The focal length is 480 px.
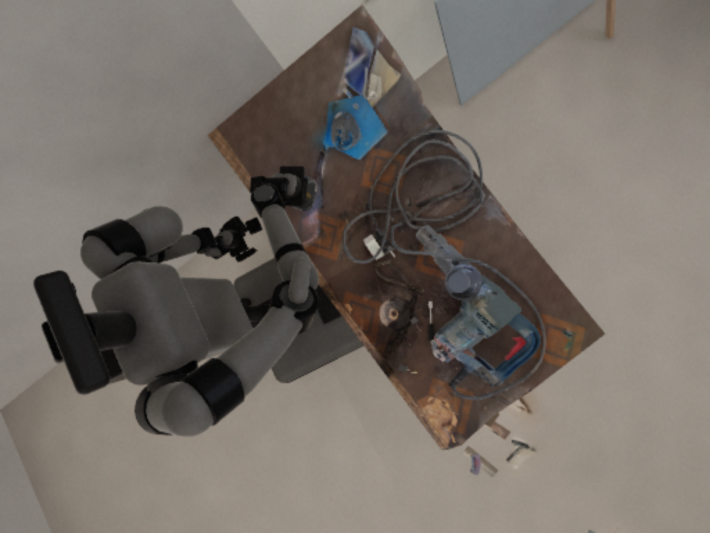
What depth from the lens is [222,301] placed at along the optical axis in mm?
1084

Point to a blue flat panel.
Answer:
(369, 124)

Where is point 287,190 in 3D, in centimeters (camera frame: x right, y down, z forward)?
(-15.5, -17.4, 110.2)

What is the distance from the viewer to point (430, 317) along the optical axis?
1.273 m

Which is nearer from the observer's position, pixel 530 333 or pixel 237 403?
pixel 237 403

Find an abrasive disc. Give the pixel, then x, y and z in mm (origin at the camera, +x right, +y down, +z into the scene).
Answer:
[387,317], at (89, 137, 1298)

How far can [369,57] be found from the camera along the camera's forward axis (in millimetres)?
1324

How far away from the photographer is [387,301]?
130.1 centimetres

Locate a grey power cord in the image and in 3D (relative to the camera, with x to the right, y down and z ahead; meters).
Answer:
[387, 247], at (0.087, -0.050, 1.279)

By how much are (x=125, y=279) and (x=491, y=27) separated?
4.920 ft

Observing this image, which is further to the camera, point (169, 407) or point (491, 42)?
point (491, 42)

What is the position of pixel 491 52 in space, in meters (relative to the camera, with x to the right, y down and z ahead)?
(0.514, -0.806, 1.799)

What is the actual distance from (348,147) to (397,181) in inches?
6.70

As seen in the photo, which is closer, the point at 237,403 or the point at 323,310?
the point at 237,403

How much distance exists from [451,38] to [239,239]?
969mm

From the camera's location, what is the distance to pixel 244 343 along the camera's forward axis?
792 mm

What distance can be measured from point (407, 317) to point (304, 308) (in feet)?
1.580

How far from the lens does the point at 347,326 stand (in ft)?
6.063

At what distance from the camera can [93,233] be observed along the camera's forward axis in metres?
0.838

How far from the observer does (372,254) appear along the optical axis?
1296 mm
